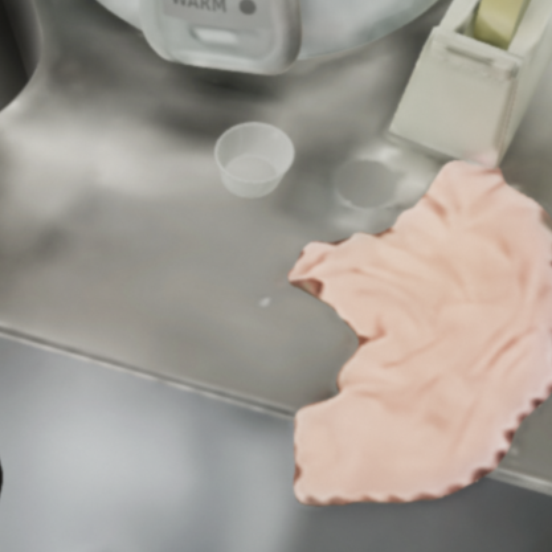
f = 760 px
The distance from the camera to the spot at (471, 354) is 17.3 inches.
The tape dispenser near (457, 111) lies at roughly 19.8 inches from the camera.
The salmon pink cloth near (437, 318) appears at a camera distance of 17.9 inches.
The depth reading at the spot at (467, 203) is 19.7 inches.
